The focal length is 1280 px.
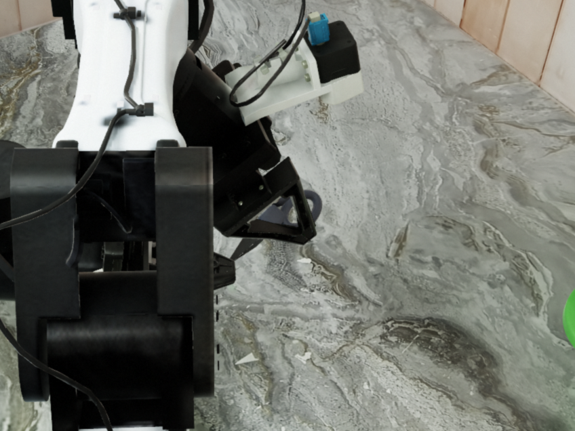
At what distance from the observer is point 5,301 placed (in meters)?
1.137

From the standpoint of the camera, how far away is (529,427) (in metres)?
1.047

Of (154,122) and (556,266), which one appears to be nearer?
(154,122)

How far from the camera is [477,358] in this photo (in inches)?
43.35

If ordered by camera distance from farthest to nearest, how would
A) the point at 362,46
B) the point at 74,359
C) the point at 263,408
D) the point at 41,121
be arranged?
1. the point at 362,46
2. the point at 41,121
3. the point at 263,408
4. the point at 74,359

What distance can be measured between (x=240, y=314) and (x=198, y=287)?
551mm

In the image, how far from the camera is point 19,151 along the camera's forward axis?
579 millimetres

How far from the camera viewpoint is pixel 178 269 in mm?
581

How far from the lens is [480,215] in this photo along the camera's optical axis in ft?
4.056

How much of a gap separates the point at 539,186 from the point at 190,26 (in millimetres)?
587

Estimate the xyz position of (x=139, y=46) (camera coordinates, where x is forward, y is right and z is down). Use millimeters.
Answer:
(655, -76, -87)

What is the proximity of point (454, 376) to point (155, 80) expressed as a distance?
0.536 metres

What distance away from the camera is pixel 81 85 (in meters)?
0.633

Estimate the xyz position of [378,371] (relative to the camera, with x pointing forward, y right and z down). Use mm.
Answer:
(1087, 78, 133)

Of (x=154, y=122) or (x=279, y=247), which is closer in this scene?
(x=154, y=122)

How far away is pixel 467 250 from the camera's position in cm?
120.0

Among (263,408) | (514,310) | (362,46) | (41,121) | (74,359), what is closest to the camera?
(74,359)

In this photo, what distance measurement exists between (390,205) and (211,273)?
2.217 ft

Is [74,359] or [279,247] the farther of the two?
[279,247]

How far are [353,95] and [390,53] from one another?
0.572 meters

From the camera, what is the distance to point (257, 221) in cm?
88.6

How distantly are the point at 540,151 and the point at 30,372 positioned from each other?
829 millimetres

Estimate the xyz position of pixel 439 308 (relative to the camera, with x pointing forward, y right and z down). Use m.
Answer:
(1.143, 0.136, 0.084)
